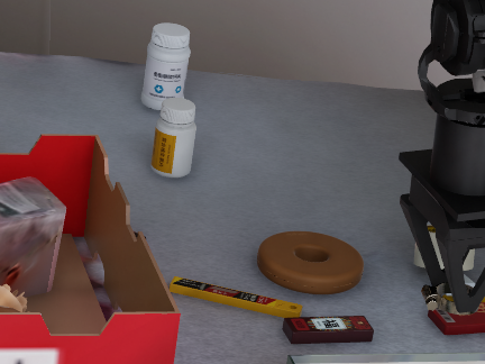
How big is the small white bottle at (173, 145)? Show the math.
Real span ≈ 4.9 cm
Edge pixels: (169, 177), (176, 123)
Span in the image = √((176 − 169)² + (177 − 123)²) = 54 px
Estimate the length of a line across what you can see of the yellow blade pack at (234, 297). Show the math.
Real span ≈ 10.7 cm
Edge pixels: (169, 283), (301, 313)
Span in the image = √((301 − 169)² + (313 − 283)²) = 135 px
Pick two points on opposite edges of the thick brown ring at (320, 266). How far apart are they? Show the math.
Real span ≈ 8.6 cm
Edge pixels: (257, 262), (363, 262)
Span in the image = 363 − 257 = 106 px
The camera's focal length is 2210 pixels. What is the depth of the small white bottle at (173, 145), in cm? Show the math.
Distance = focal length × real span / span in the image = 2210 × 4.9 / 54 = 200.5 cm
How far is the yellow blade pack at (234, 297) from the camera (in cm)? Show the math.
Distance = focal length × real span / span in the image = 2210 × 10.7 / 135 = 175.2 cm
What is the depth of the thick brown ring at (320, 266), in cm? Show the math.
Distance = focal length × real span / span in the image = 2210 × 8.6 / 106 = 179.3 cm
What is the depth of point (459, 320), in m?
1.738
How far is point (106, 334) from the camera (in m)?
1.524
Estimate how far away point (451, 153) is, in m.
1.571
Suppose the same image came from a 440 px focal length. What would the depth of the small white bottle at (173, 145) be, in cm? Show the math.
Distance = focal length × real span / span in the image = 440 × 4.9 / 54 = 39.9 cm
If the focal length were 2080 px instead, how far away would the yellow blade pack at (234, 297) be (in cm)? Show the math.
Distance = focal length × real span / span in the image = 2080 × 10.7 / 135 = 164.9 cm
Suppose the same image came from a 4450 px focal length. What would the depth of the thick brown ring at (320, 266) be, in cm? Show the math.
Distance = focal length × real span / span in the image = 4450 × 8.6 / 106 = 361.0 cm
